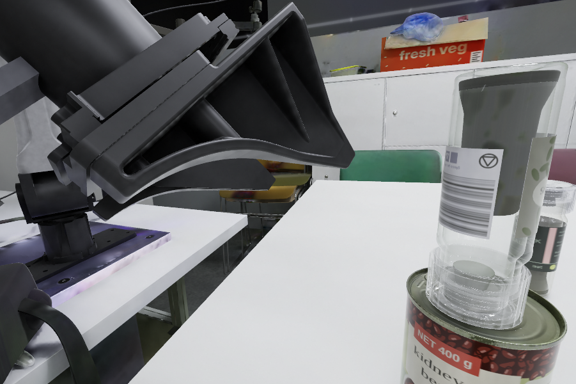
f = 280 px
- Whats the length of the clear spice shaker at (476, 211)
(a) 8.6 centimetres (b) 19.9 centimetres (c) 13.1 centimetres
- c
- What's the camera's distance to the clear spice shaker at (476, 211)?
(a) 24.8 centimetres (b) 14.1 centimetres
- b
